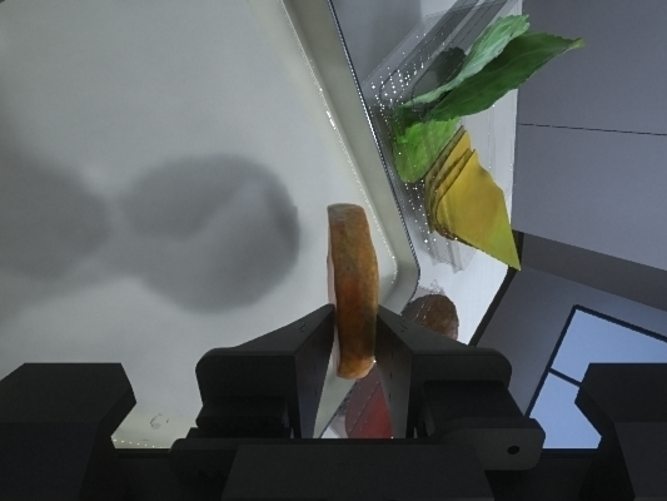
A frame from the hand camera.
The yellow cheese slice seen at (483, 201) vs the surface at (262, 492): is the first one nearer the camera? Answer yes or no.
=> No.
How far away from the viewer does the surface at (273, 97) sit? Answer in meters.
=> 0.187 meters.
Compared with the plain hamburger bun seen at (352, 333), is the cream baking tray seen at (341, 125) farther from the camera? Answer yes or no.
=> Yes.
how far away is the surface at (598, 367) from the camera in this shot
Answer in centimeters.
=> 7.8 centimeters.
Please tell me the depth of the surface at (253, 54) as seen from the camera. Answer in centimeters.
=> 17.1 centimeters.
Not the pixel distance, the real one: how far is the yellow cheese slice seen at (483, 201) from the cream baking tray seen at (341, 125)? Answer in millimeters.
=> 191 millimeters.
